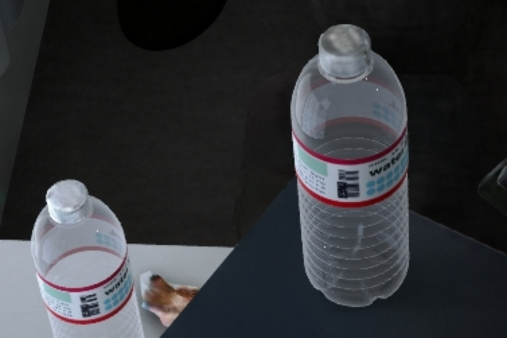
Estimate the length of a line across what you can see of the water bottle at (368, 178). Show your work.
Actual size ≈ 6.1 cm
Edge pixels: (297, 182), (407, 177)
Apparent size = √((407 − 297)² + (182 − 177)²) = 110 px
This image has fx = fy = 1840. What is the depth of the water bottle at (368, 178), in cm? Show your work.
Distance = focal length × actual size ÷ apparent size = 1840 × 6.1 ÷ 110 = 102.0 cm
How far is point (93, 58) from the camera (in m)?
2.62
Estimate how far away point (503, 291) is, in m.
1.09
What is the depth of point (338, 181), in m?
1.00
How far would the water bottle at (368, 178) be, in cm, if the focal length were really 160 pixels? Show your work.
Distance = focal length × actual size ÷ apparent size = 160 × 6.1 ÷ 110 = 8.9 cm
